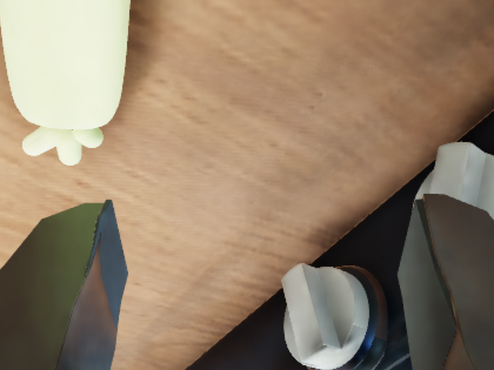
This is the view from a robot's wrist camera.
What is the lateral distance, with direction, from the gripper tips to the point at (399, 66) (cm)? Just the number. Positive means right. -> +3.1
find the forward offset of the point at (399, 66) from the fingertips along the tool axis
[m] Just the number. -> 0.042
